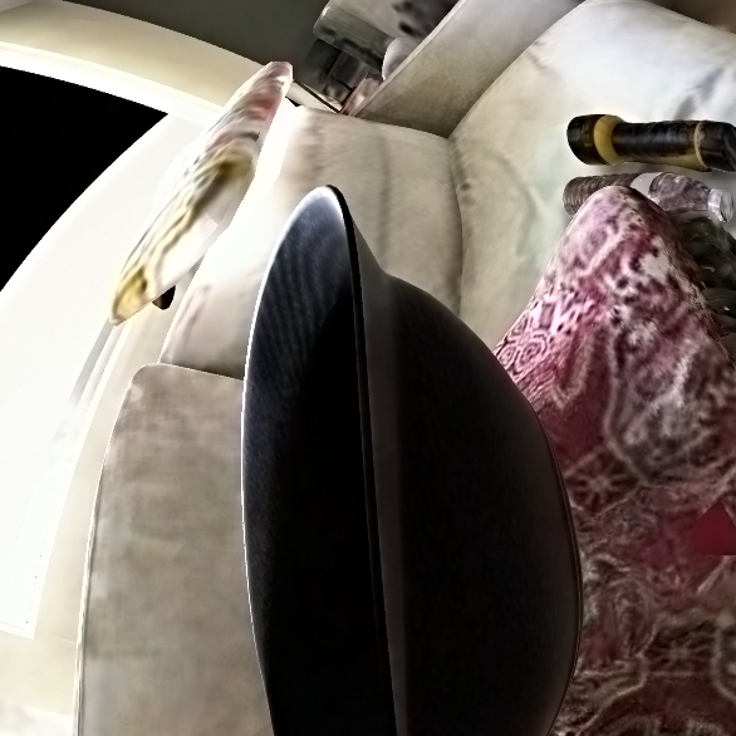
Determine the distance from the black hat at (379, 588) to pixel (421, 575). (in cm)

The direct distance between the black hat at (379, 588) and pixel (421, 575) works out to 3.4 centimetres.

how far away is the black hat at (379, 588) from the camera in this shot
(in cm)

Looking through the camera, the black hat at (379, 588) is about 6.5 centimetres away.

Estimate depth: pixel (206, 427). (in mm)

The depth of pixel (206, 427) is 470 millimetres.

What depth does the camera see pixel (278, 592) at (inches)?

The distance from the camera to pixel (278, 592) is 8.9 inches.

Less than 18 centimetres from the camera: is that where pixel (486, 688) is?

yes

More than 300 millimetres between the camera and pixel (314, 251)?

no

